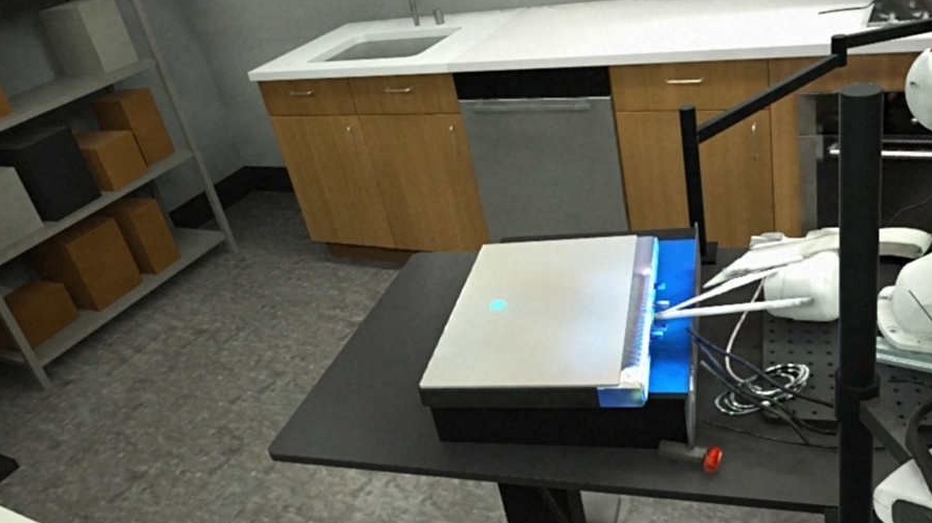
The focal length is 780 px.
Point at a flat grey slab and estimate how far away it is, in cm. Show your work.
Position in the image: (544, 300)
Edge pixels: (449, 321), (652, 321)
Apparent size = 652 - 449 = 203 px
Real size ≈ 29.9 cm
Depth = focal length × real size / apparent size = 780 × 29.9 / 203 = 114.9 cm
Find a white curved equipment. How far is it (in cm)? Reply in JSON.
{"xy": [808, 289], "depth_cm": 112.7}
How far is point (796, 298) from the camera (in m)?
1.139
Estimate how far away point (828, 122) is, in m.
2.076
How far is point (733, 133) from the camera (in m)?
2.235
